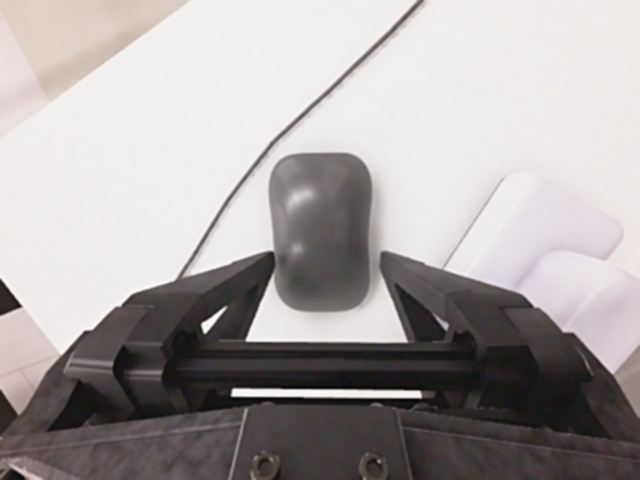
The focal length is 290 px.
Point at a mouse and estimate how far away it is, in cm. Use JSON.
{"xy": [305, 203], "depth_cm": 15.5}
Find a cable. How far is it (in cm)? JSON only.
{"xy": [261, 155], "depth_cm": 18.3}
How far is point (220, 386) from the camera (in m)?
0.09
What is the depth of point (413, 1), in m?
0.17
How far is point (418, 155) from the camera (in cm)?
18.3
